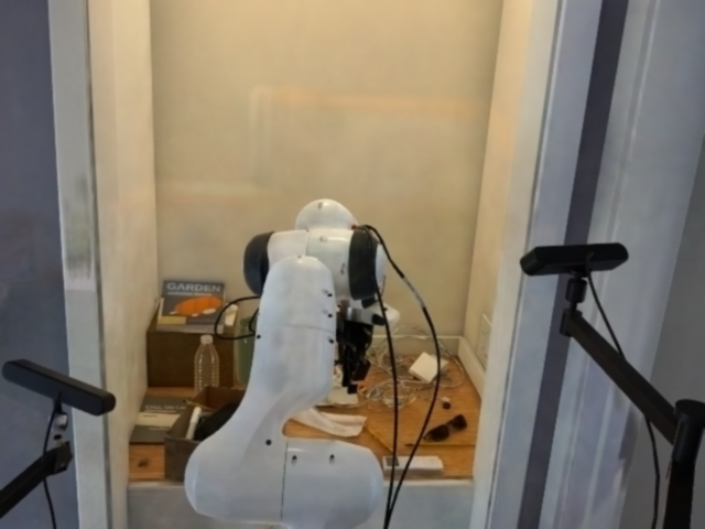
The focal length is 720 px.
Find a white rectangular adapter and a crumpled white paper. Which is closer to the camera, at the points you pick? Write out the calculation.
White rectangular adapter: pixel (429, 373), depth ≈ 199.0 cm
Crumpled white paper: pixel (343, 429), depth ≈ 174.2 cm
Depths: 174.2 < 199.0
Closer: crumpled white paper
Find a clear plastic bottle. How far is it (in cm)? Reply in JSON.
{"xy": [206, 358], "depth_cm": 176.4}
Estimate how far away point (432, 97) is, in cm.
193.7
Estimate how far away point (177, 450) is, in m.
1.497
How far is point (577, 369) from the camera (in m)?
1.350
